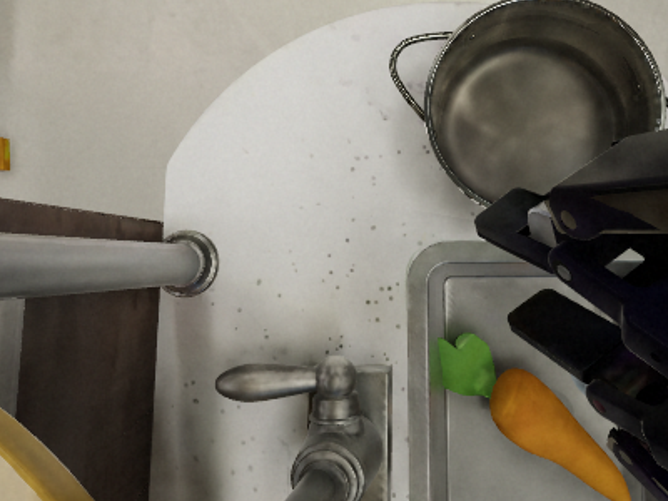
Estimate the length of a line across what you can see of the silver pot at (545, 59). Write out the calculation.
Physical span ≈ 12.8 cm
Opposite edges: (429, 138), (640, 37)
Apparent span = √((640 − 429)² + (138 − 37)²) = 234 px
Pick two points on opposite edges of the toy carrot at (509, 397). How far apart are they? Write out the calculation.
Physical span ≈ 16.3 cm
Opposite edges: (437, 340), (629, 493)
Apparent span = √((629 − 437)² + (493 − 340)²) = 246 px
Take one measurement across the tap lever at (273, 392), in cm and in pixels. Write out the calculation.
Physical span ≈ 7.2 cm
Opposite edges: (224, 397), (355, 385)
Apparent span = √((355 − 224)² + (397 − 385)²) = 132 px
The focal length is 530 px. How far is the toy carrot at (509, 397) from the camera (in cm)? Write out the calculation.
Depth = focal length × physical span ÷ apparent span = 530 × 16.3 ÷ 246 = 35.1 cm
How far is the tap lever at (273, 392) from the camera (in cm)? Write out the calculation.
Depth = focal length × physical span ÷ apparent span = 530 × 7.2 ÷ 132 = 28.9 cm
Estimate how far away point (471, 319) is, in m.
0.403
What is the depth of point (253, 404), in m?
0.349
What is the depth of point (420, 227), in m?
0.351
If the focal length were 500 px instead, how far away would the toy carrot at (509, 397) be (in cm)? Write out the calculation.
Depth = focal length × physical span ÷ apparent span = 500 × 16.3 ÷ 246 = 33.1 cm
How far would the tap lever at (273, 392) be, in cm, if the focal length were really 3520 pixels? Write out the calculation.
Depth = focal length × physical span ÷ apparent span = 3520 × 7.2 ÷ 132 = 192.0 cm
